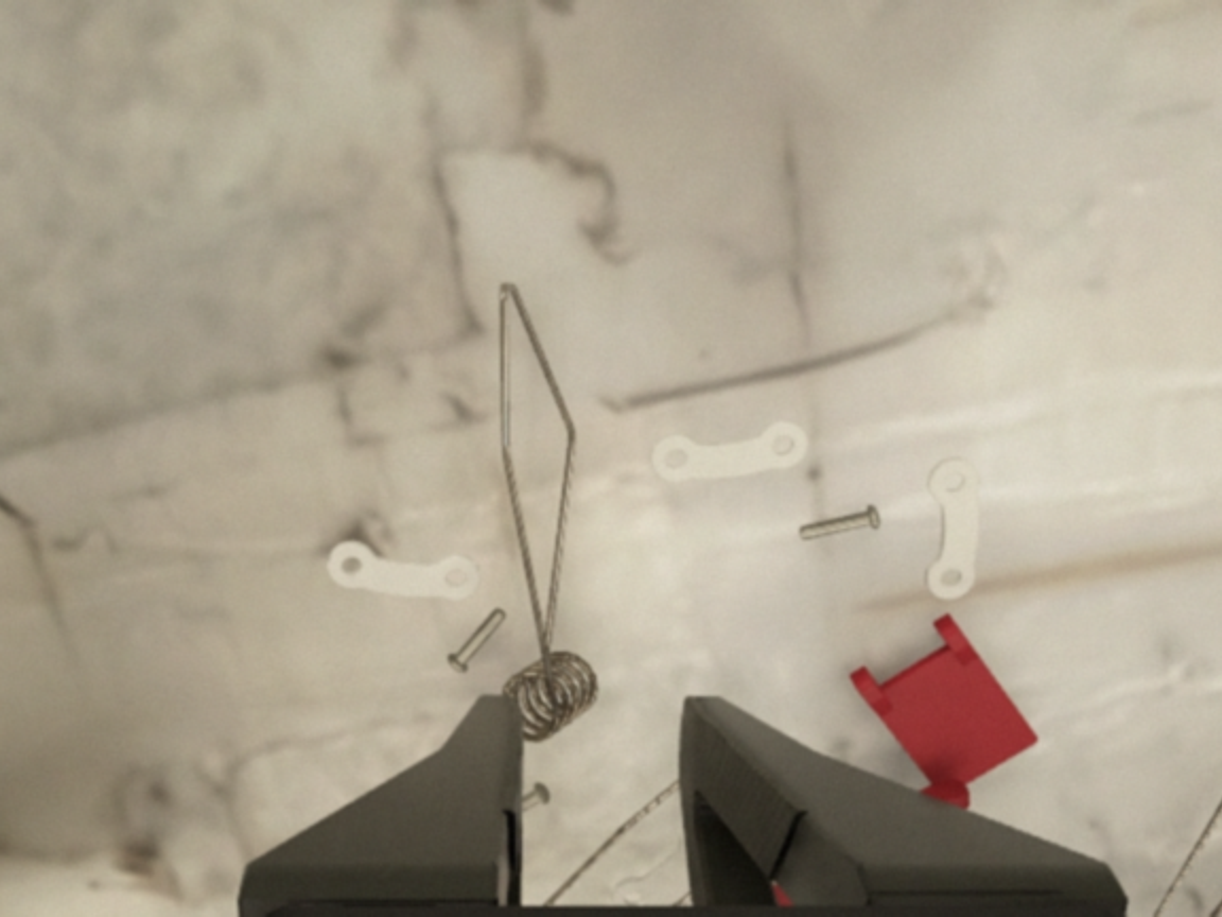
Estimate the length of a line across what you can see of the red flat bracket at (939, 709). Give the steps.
Real span: about 1.7 cm
Endpoints: (898, 740), (992, 672)
Apparent span = sqrt((992 - 898)^2 + (740 - 672)^2) = 116 px
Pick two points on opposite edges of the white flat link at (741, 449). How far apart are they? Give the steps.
Real span: about 2.2 cm
Endpoints: (651, 461), (807, 442)
Apparent span = sqrt((807 - 651)^2 + (461 - 442)^2) = 157 px
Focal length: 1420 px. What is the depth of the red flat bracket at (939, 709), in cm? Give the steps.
Depth = focal length * real span / apparent span = 1420 * 1.7 / 116 = 20.8 cm
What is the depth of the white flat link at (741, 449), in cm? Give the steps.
Depth = focal length * real span / apparent span = 1420 * 2.2 / 157 = 19.9 cm
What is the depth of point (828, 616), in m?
0.207
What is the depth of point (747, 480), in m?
0.199
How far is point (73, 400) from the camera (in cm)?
19.3
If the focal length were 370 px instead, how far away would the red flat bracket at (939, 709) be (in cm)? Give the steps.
Depth = focal length * real span / apparent span = 370 * 1.7 / 116 = 5.4 cm
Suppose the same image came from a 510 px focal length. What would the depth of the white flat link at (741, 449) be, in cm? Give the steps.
Depth = focal length * real span / apparent span = 510 * 2.2 / 157 = 7.1 cm
